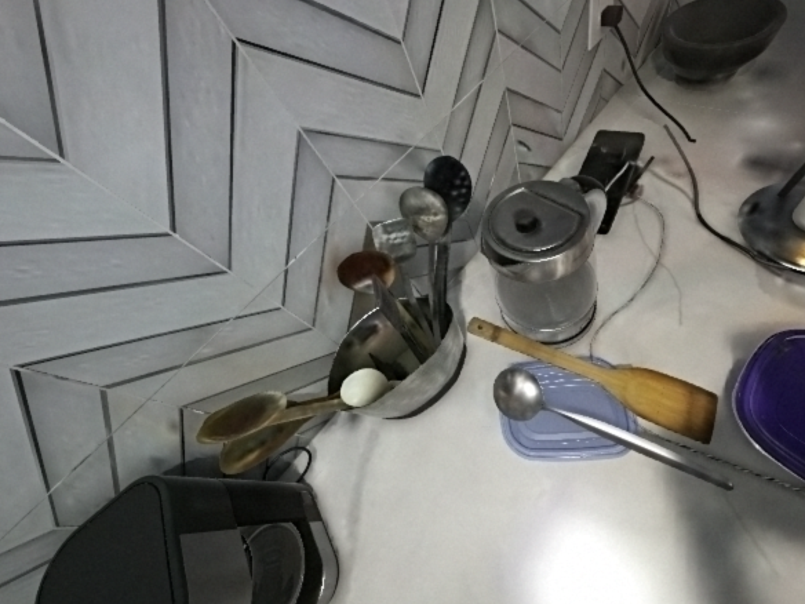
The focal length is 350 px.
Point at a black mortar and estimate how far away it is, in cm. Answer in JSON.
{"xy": [710, 25], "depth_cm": 73.6}
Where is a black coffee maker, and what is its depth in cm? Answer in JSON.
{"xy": [171, 552], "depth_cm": 30.7}
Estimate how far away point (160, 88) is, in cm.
25.8
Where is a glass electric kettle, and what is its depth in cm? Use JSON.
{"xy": [560, 259], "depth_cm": 37.3}
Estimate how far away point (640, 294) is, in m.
0.553
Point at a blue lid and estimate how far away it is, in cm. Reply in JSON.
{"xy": [563, 437], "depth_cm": 41.7}
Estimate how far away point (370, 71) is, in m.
0.367
